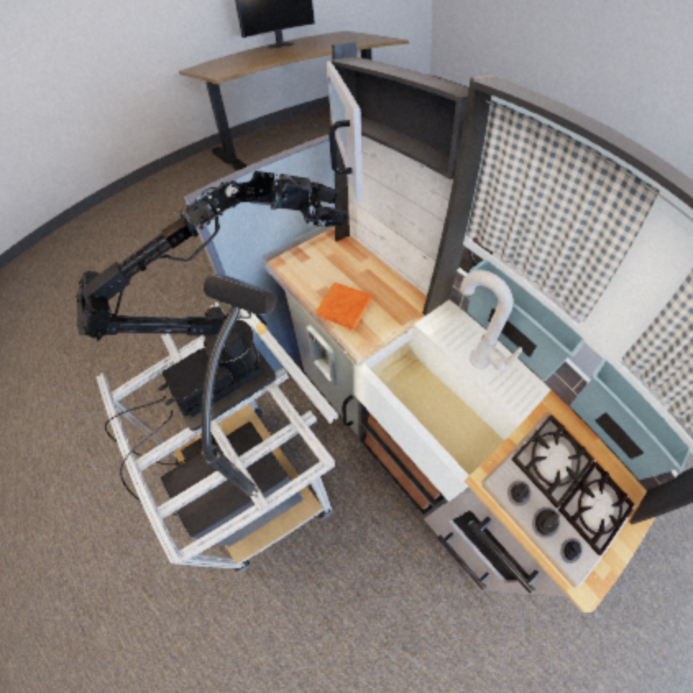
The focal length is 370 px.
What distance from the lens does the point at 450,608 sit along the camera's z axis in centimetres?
90.0

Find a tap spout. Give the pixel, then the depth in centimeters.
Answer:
(504, 293), 59.4 centimeters

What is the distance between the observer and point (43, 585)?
85.1 centimetres

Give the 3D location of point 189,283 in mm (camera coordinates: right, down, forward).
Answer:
(-758, -306, 1668)

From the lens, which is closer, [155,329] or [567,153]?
[567,153]

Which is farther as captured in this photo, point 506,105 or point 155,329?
point 155,329

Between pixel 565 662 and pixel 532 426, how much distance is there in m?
0.922

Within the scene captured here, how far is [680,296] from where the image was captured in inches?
14.31

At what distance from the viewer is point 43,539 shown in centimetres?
95.6

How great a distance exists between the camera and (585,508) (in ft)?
1.795

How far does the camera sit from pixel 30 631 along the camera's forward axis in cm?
72.7

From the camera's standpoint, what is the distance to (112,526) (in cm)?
102.6

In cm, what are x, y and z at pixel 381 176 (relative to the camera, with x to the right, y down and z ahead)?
(8.1, -36.8, 74.6)

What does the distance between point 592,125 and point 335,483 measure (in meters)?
1.131

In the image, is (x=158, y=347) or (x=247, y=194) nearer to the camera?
(x=247, y=194)

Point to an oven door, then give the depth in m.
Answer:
[481, 549], 0.784 m

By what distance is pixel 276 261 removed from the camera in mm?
955

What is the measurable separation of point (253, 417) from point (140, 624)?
836 millimetres

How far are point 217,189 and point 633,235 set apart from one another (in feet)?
1.921

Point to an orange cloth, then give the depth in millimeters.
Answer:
(335, 311), 843 millimeters
